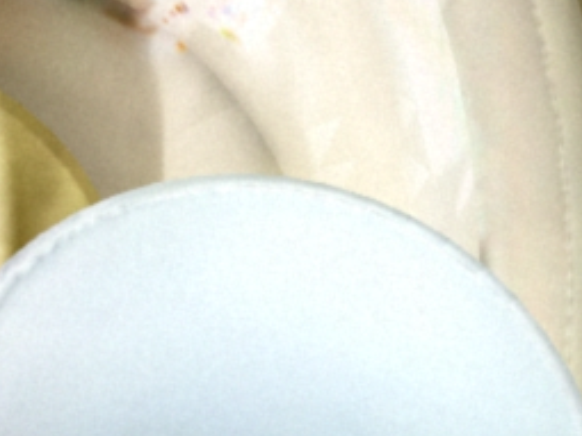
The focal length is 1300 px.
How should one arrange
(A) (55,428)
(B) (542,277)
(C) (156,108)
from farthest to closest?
(C) (156,108) → (B) (542,277) → (A) (55,428)

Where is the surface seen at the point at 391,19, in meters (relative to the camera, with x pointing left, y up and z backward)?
(-0.014, 0.027, -0.182)

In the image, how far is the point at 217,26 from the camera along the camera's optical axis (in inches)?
11.41

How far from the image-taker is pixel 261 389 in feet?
0.24

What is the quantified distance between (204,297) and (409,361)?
0.040 ft

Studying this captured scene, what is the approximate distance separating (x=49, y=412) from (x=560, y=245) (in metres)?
0.10

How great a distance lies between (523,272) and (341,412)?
0.09m

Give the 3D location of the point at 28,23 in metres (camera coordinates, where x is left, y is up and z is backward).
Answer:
(0.064, 0.047, -0.322)

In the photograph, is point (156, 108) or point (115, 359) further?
point (156, 108)

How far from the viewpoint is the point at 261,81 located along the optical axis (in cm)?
28.7

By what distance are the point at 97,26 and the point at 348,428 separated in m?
0.26

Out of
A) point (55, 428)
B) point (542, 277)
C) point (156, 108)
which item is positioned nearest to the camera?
point (55, 428)

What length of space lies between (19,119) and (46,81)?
0.215 ft

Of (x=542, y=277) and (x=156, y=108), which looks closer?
(x=542, y=277)

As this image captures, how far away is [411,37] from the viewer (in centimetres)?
17.7

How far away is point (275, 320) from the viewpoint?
74 millimetres

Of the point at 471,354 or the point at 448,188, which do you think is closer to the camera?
the point at 471,354

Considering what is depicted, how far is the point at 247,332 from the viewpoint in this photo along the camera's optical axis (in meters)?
0.07

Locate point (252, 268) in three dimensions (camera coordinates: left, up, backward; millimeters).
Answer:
(2, -3, -75)

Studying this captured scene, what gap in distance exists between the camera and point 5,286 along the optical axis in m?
0.07

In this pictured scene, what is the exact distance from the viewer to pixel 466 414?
0.07 m

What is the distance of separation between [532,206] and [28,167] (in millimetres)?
139

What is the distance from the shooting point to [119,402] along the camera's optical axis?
0.239 feet
